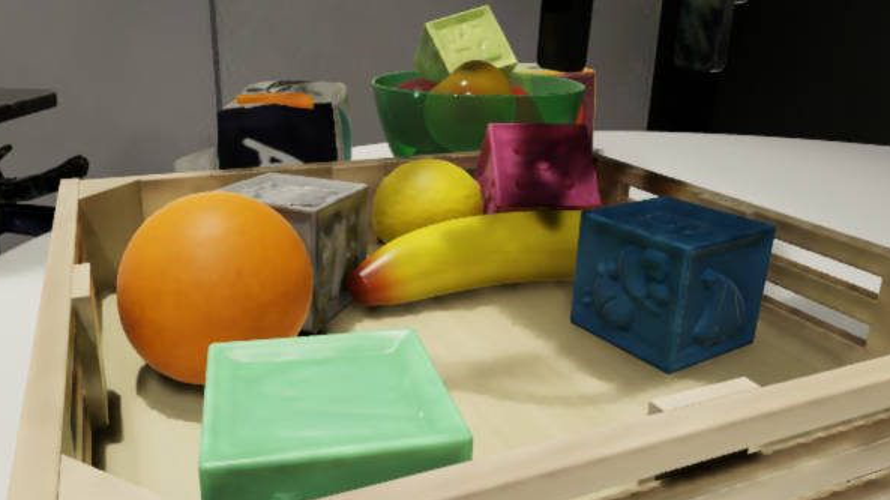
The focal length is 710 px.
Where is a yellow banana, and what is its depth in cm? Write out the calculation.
Pixel: (554, 251)
Endpoints: (460, 219), (470, 289)
Size in pixels = sqrt((470 - 460)^2 + (289 - 219)^2) = 71 px
Physical size: about 3.4 cm
Distance = focal length * physical size / size in pixels = 710 * 3.4 / 71 = 34.0 cm
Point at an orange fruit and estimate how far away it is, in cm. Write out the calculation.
Pixel: (260, 259)
Endpoints: (122, 327), (298, 236)
Size in pixels = sqrt((298 - 122)^2 + (327 - 236)^2) = 198 px
Physical size: about 6.8 cm
Distance = focal length * physical size / size in pixels = 710 * 6.8 / 198 = 24.4 cm
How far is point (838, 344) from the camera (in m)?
0.291
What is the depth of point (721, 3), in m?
0.287
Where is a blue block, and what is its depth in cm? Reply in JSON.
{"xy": [683, 253], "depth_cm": 26.1}
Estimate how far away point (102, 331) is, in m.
0.305
